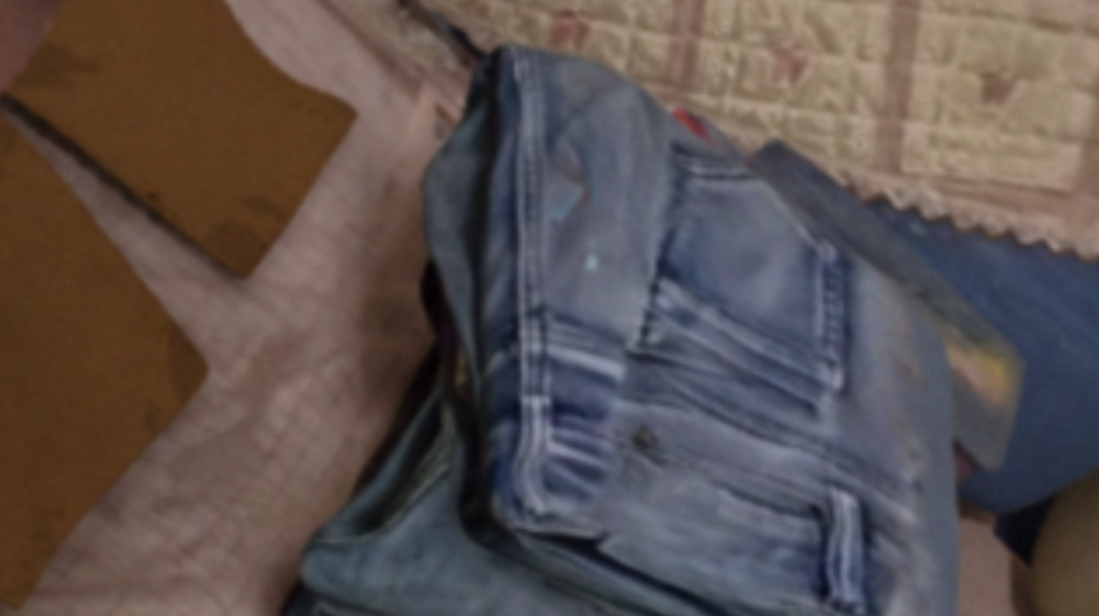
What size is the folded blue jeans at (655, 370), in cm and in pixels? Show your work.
True span ~ 28.4 cm
Edges: (424, 239), (958, 541)
Span in pixels = sqrt((958 - 424)**2 + (541 - 239)**2) = 613 px
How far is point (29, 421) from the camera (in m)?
0.943
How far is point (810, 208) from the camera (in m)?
1.160
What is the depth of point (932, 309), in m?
1.181
